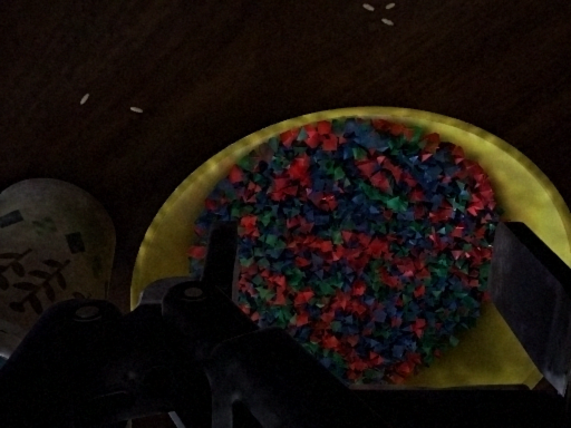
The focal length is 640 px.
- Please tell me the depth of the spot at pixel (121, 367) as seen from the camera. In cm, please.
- Around 11.3 centimeters.
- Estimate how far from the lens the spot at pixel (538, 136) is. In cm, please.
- Roughly 29.4 centimeters from the viewpoint.
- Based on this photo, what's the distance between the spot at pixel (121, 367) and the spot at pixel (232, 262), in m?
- Approximately 0.034 meters.
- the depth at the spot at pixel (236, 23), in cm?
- The camera is 26.4 centimeters from the spot at pixel (236, 23).
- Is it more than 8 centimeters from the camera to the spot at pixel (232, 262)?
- Yes.
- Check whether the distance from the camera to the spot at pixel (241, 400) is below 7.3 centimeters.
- No.
